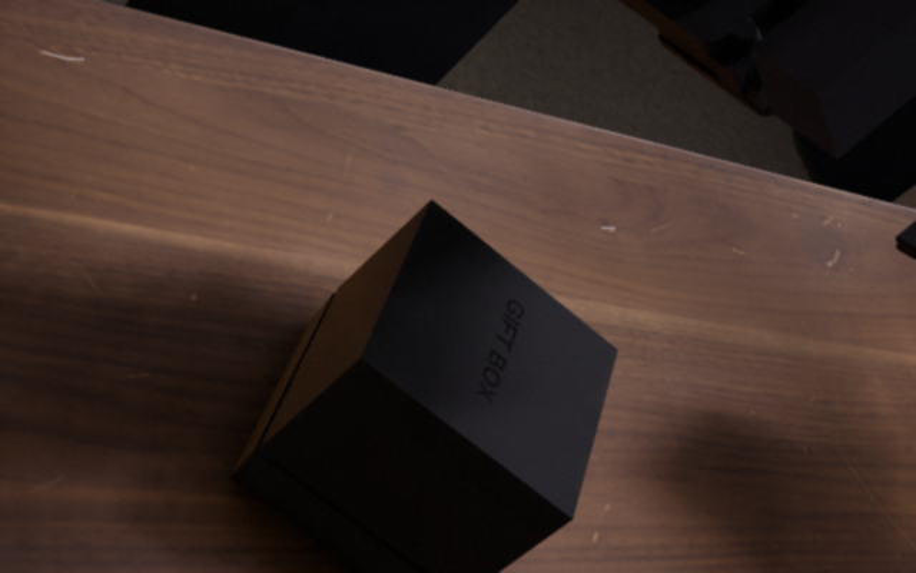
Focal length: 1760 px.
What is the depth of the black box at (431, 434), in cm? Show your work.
Actual size ≈ 10.4 cm
Edge pixels: (365, 527), (540, 286)
Size in pixels = √((540 - 365)² + (527 - 286)²) = 298 px
Depth = focal length · actual size / size in pixels = 1760 · 10.4 / 298 = 61.4 cm
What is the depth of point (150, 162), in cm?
65.1
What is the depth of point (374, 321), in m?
0.559
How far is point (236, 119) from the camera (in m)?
0.695
